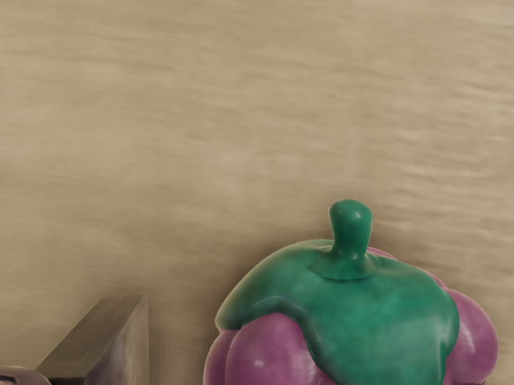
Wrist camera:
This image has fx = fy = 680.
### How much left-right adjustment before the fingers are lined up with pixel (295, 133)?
9 mm to the left

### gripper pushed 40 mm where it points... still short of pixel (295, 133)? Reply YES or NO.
NO

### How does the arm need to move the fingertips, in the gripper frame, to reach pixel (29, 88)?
61 mm to the left, 44 mm up, 18 mm forward

